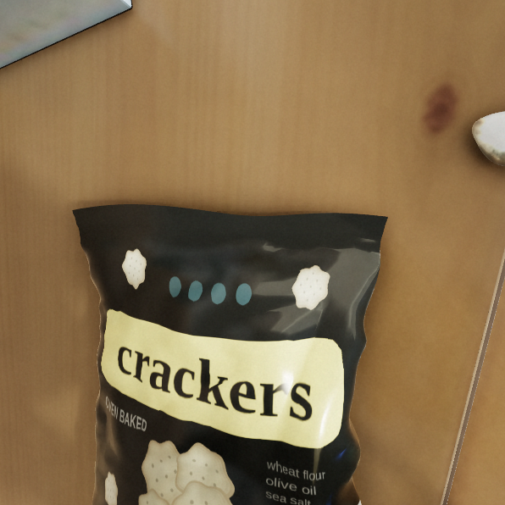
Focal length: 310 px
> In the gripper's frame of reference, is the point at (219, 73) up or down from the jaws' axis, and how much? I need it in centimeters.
Go 14 cm up.
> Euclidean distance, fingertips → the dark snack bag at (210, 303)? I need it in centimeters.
It's 6 cm.
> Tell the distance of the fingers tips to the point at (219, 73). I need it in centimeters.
That's about 15 cm.
